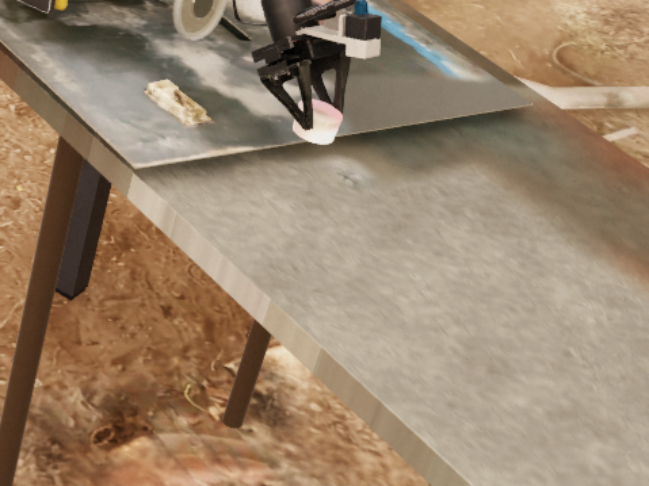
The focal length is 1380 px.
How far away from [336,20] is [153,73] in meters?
0.257

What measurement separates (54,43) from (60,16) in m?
0.079

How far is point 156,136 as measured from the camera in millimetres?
1536

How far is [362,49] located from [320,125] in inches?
4.25

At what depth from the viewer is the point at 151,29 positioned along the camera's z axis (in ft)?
5.787

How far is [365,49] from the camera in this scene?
1.504 m

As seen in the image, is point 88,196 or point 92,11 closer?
point 92,11

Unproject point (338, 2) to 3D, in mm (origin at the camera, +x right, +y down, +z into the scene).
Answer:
(15, -264, 1511)

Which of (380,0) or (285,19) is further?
(380,0)

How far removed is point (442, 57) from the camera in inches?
77.00

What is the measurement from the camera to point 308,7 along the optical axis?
5.117 feet

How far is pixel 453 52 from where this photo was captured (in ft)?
6.509

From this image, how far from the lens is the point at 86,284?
2.639 meters

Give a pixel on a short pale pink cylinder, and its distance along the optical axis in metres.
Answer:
(328,121), 1.569 metres

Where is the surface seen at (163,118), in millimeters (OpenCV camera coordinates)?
(-183, -142, 1574)

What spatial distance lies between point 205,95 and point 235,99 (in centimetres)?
3.7

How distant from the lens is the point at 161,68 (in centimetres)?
167.9

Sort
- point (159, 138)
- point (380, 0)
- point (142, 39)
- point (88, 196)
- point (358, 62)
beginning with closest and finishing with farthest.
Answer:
point (159, 138) < point (142, 39) < point (358, 62) < point (380, 0) < point (88, 196)
